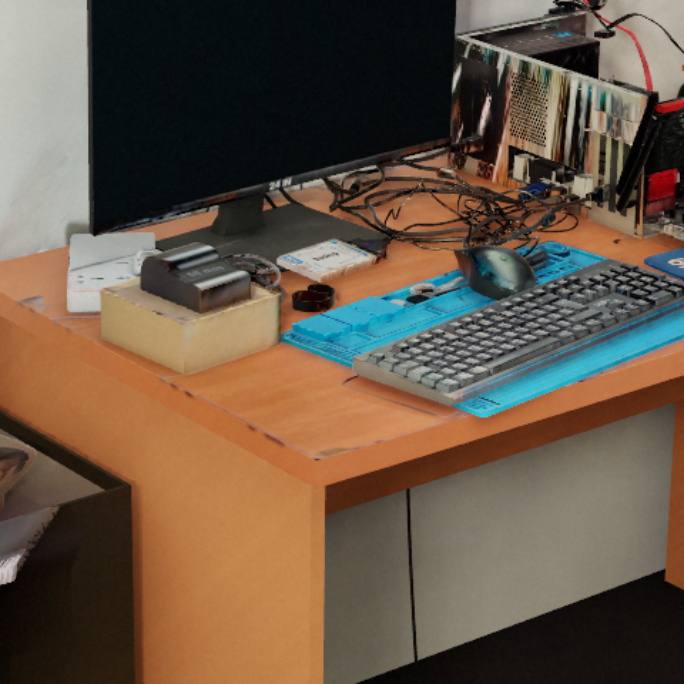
[request] Would a 0.07 m slot accommodate the black block near [184, 277] widthwise? Answer yes or no.
[reply] No.
[request] What distance separates the beige box from the camera?
[reply] 2.84 m.
[request] What's the z-distance of the black block near [184, 277] from the camera?
[reply] 2.87 m.
